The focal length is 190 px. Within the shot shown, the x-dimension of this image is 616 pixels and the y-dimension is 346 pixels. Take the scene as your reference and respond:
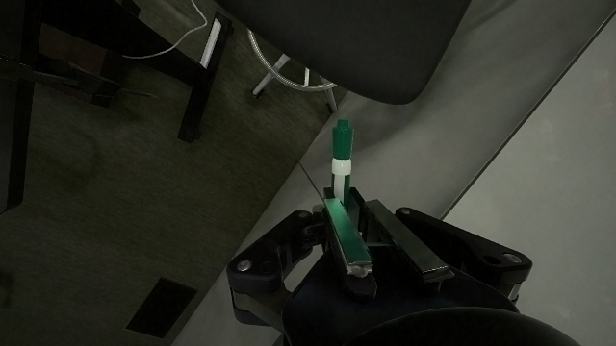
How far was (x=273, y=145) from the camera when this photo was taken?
1092 mm

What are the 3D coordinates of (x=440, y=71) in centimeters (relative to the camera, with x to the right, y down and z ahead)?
(31.5, -24.2, 46.0)

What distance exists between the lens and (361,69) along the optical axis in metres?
0.34

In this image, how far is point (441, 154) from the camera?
1.078 ft

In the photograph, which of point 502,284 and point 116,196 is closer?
point 502,284

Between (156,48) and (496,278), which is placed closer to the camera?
(496,278)

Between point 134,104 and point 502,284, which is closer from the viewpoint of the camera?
point 502,284

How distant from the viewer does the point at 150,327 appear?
49.60 inches

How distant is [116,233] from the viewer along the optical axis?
1.06 metres

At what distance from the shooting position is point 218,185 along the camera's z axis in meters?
1.10

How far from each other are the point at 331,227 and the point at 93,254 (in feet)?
5.26

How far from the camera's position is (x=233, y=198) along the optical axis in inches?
44.56

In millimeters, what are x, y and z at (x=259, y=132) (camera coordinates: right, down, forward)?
(-266, -224, 1058)

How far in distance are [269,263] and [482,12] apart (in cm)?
69.6

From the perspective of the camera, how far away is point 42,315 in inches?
43.86

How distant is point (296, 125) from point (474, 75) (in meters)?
0.82

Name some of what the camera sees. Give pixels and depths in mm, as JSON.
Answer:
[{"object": "marker", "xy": [341, 176], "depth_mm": 153}, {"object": "black chair", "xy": [311, 35], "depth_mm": 315}]

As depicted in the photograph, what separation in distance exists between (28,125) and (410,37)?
0.55 meters
